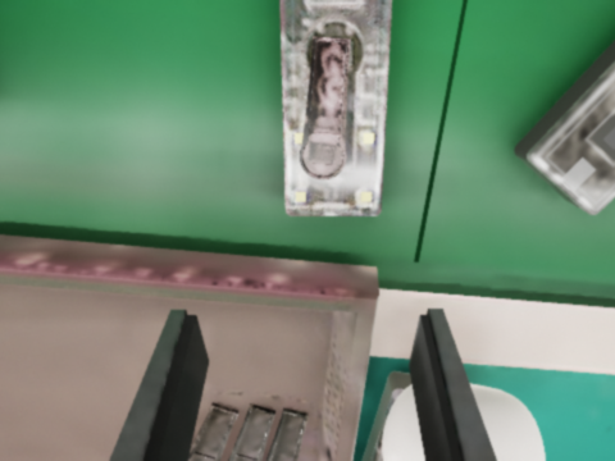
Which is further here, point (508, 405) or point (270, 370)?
point (270, 370)

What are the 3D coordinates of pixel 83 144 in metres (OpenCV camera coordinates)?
(-0.106, -0.041, 0.215)

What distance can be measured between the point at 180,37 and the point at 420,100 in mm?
111

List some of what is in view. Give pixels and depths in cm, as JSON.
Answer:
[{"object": "electronic gadget", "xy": [361, 122], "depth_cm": 18.5}]

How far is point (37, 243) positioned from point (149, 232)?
5.0 cm

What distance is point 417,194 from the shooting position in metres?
0.220

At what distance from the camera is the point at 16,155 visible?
0.218 meters

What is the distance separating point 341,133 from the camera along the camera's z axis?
0.184 metres

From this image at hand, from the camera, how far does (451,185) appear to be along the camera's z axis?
0.218m

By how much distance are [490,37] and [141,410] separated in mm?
195

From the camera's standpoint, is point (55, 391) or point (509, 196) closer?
point (509, 196)

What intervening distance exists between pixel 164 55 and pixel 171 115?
0.026 meters

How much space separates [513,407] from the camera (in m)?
0.175

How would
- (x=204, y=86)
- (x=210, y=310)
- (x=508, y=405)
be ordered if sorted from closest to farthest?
(x=508, y=405), (x=204, y=86), (x=210, y=310)

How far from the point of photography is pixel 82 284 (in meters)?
0.201

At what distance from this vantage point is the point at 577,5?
0.621ft

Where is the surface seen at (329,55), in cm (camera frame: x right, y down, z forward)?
(0.9, -6.8, 17.5)

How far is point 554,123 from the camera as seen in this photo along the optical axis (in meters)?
0.190
